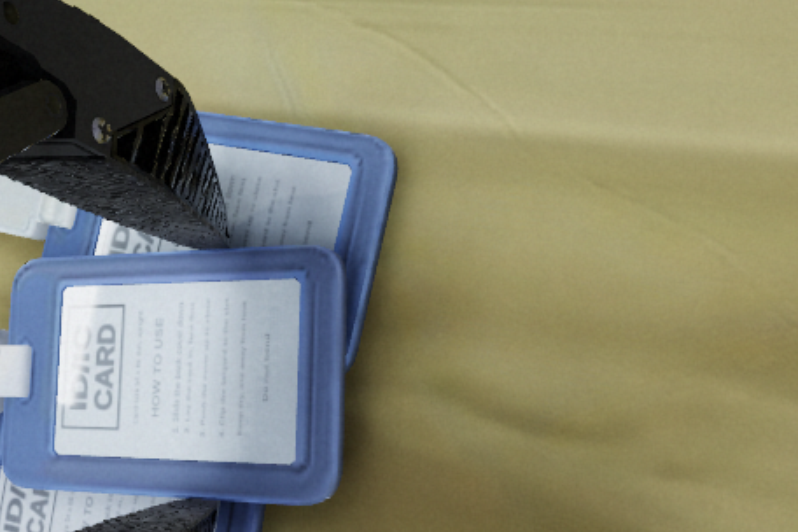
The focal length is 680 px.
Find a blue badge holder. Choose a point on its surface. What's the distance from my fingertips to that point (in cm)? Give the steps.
Where the fingertips would meet: pixel (219, 373), depth ~ 19.8 cm
Blue badge holder: pixel (247, 352), depth ~ 18.4 cm
Ahead = object depth - fingertip depth = 18.4 - 19.8 = -1.4 cm
Right of the fingertips ~ 1.3 cm
Down from the fingertips ~ -0.7 cm
Distance = sqrt(ahead**2 + right**2 + down**2) = sqrt((-1.4)**2 + 1.3**2 + (-0.7)**2) = 2.0 cm
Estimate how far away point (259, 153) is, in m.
0.194
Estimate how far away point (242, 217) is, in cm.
19.4
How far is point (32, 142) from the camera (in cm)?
10.6
